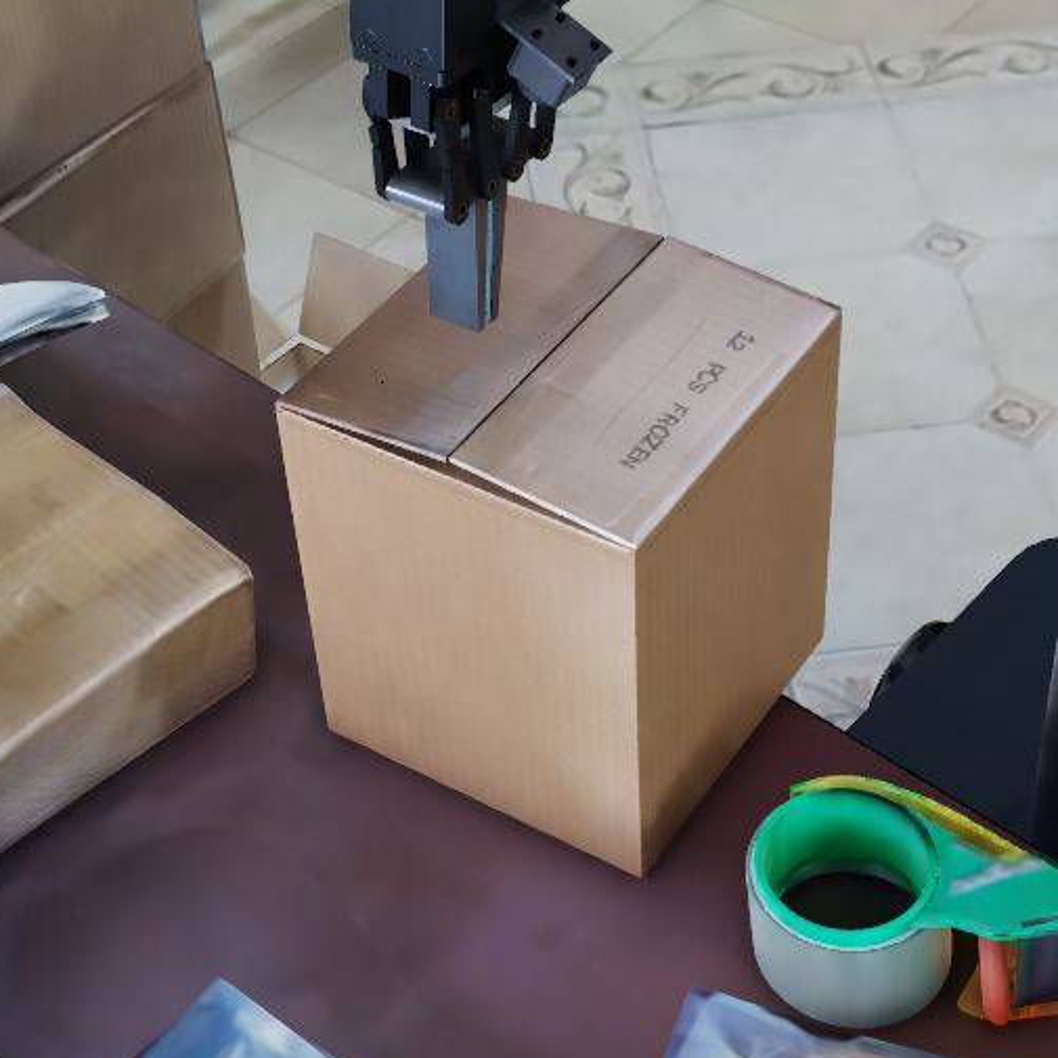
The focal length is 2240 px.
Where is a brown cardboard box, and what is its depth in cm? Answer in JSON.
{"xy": [549, 470], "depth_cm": 86.8}
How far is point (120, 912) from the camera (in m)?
0.976
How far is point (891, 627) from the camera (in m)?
2.099
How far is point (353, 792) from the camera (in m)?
1.020
